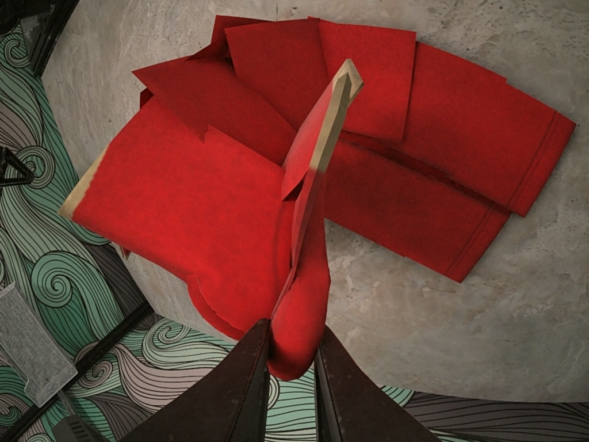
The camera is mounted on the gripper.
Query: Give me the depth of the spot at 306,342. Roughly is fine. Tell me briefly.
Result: Depth: 8 cm.
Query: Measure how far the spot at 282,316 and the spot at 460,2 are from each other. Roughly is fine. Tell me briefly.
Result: Straight line: 21 cm.
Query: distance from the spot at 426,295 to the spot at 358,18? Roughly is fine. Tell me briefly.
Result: Straight line: 26 cm.
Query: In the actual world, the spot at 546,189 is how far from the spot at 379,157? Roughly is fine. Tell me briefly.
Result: The distance is about 14 cm.
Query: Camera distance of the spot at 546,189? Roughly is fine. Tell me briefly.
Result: Roughly 17 cm from the viewpoint.
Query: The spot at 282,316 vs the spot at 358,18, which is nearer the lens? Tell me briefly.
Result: The spot at 282,316 is nearer.
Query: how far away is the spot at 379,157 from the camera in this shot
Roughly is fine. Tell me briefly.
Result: Depth: 23 cm.
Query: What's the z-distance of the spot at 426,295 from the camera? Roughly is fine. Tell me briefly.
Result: Somewhere near 28 cm.
